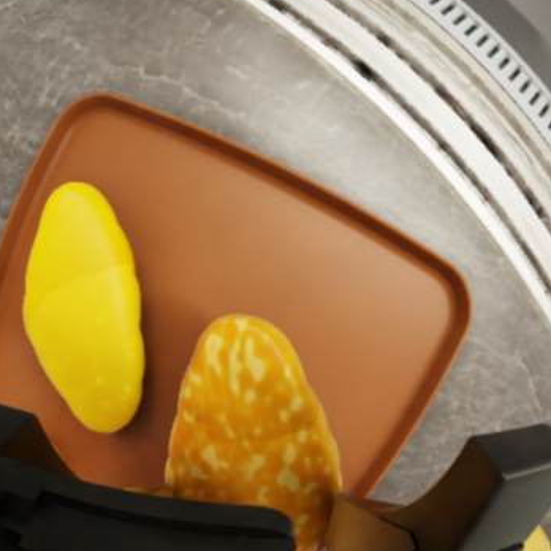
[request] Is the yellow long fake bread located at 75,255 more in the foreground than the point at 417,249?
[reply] Yes
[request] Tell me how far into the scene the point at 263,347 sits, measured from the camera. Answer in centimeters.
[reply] 10.7
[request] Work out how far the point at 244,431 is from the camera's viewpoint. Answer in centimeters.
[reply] 10.8
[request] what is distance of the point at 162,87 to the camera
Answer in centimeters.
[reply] 18.1
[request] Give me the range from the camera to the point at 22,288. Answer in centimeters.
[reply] 18.2
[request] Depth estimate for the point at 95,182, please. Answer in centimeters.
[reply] 17.9
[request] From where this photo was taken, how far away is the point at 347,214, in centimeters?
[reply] 17.5
